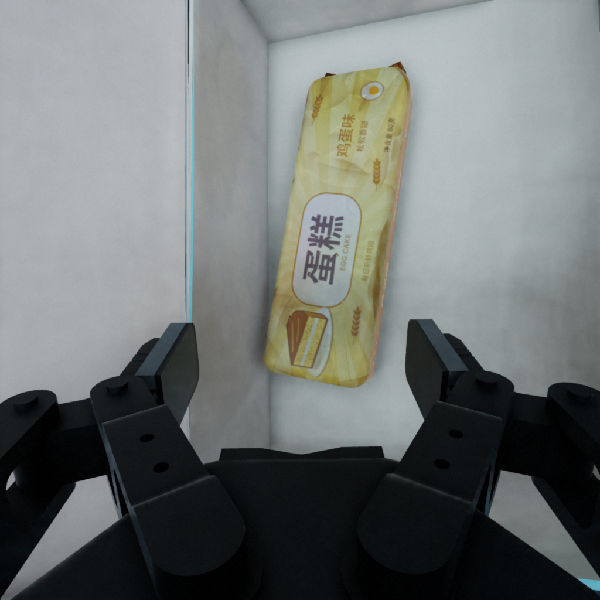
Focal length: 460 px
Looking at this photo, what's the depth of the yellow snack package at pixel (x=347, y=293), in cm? 25.3 cm
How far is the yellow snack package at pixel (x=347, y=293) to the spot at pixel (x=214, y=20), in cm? 15.7 cm
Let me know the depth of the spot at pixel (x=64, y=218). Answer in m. 0.180 m
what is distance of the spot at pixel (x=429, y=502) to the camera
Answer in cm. 6.3 cm
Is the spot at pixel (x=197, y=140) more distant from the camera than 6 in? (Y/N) Y
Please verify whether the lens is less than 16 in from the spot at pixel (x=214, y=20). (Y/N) Y
